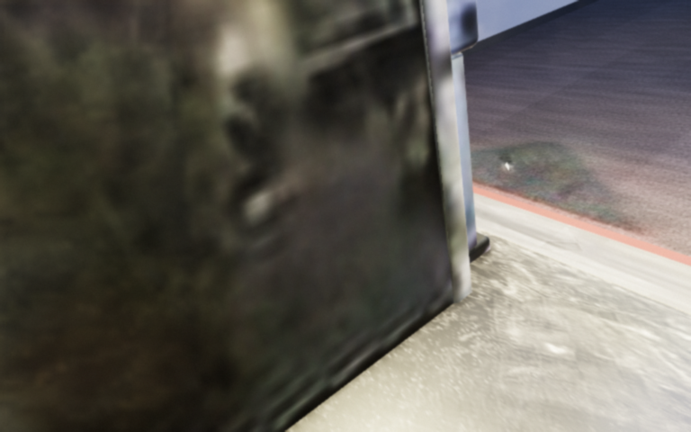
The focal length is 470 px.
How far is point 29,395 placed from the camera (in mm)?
288

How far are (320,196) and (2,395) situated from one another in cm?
24.1

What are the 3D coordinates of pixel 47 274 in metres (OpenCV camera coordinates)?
(-0.174, 0.034, 0.274)

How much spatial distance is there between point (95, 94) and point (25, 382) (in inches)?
7.03

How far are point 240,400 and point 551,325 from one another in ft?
1.02

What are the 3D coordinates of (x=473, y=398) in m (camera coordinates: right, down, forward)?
(0.116, 0.165, 0.424)

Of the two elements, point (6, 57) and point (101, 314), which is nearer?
point (6, 57)

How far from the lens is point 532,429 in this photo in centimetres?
38.8

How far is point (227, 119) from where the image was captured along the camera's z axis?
0.31 meters

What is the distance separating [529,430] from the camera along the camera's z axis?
0.39m

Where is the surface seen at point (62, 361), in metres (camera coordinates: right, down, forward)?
(-0.177, 0.091, 0.293)

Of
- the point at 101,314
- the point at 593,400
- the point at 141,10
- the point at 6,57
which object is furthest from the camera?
the point at 593,400

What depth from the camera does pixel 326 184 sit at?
14.75 inches

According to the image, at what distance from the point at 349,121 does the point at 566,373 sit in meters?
0.30

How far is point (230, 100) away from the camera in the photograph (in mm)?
308

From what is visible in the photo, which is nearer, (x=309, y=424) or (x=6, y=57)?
(x=6, y=57)

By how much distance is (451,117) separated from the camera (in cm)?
43.3

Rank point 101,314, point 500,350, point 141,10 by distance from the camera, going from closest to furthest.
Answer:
point 141,10
point 101,314
point 500,350

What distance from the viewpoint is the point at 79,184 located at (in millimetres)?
270

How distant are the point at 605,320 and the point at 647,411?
0.342 feet

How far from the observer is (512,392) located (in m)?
0.42

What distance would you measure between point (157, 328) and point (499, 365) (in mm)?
311

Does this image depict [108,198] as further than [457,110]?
No
